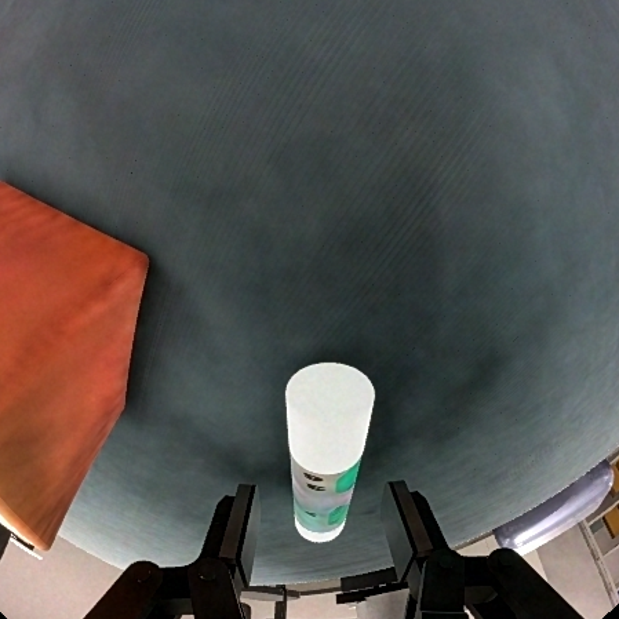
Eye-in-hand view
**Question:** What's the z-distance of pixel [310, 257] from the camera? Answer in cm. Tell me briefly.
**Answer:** 7.4 cm from the camera.

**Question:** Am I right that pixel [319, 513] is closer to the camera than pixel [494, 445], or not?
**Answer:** Yes

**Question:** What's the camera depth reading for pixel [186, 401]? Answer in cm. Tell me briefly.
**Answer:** It's about 9.7 cm away.

